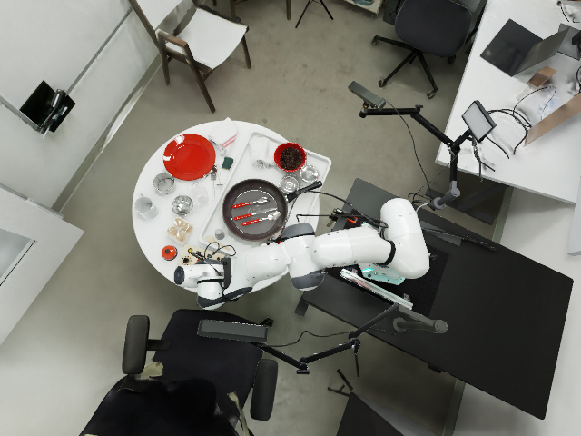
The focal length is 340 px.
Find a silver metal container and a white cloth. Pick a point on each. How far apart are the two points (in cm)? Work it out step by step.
Silver metal container: pixel (162, 181), depth ≈ 167.0 cm
White cloth: pixel (260, 155), depth ≈ 167.4 cm
Gap in the image plane ≈ 49.9 cm
Depth gap = 167.4 - 167.0 = 0.4 cm
Straight-line distance = sqrt(gap in the image plane^2 + depth gap^2) = sqrt(49.9^2 + 0.4^2) = 49.9 cm
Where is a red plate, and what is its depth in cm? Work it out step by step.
Position in the image: (188, 164)
Edges: (163, 157), (215, 157)
Apparent size = 215 - 163 = 52 px
Real size ≈ 25.7 cm
Distance = focal length * real size / apparent size = 340 * 25.7 / 52 = 168.0 cm
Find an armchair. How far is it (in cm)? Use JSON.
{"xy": [211, 29], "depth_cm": 238.1}
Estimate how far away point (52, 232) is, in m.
2.003
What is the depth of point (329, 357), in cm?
218.4
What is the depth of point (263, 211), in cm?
165.2
